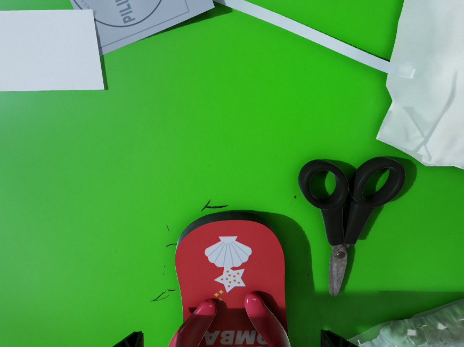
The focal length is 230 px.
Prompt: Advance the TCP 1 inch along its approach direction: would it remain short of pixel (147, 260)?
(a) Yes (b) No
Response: (b)

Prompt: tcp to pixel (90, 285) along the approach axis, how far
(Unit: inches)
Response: 0.8 inches.

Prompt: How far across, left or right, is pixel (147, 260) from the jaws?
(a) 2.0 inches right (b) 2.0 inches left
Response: (b)

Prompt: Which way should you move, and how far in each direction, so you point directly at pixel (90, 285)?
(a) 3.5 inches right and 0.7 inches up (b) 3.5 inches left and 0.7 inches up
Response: (b)

